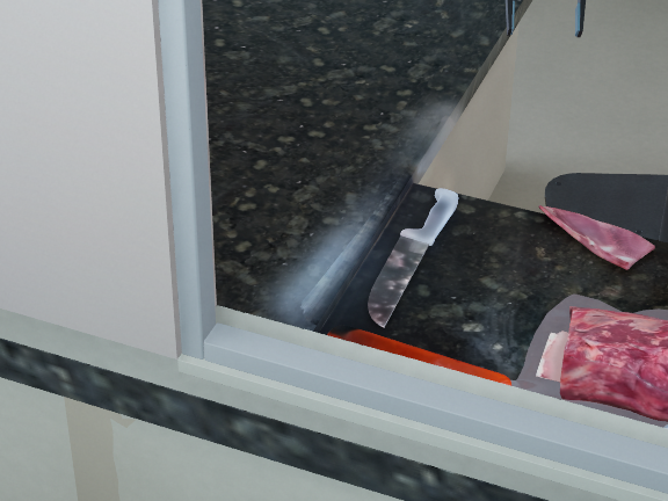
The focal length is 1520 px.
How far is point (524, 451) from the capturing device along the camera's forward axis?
169.6cm

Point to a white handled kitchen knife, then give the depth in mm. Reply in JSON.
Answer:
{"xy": [404, 266], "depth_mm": 2292}

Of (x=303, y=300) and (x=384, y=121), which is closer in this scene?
(x=303, y=300)

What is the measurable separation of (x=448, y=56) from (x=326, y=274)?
669mm

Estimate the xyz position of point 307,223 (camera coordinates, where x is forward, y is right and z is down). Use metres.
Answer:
(2.356, -0.040, -0.042)

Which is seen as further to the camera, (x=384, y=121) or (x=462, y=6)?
(x=462, y=6)

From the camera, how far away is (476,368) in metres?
2.065

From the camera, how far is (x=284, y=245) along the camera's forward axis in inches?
90.98

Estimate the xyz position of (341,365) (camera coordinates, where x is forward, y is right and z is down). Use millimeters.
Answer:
(1764, 9, 134)

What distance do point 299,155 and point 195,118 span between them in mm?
890

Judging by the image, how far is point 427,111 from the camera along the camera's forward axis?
2.610 m

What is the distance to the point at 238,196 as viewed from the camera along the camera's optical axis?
2.409 metres

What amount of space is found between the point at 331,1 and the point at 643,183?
76.5 cm

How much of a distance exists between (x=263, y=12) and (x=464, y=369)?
1067mm

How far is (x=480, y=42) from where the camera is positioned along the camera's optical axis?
9.179 feet

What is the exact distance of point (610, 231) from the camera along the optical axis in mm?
2363

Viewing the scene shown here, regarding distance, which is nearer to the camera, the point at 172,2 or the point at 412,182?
the point at 172,2

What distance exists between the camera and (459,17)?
112.94 inches
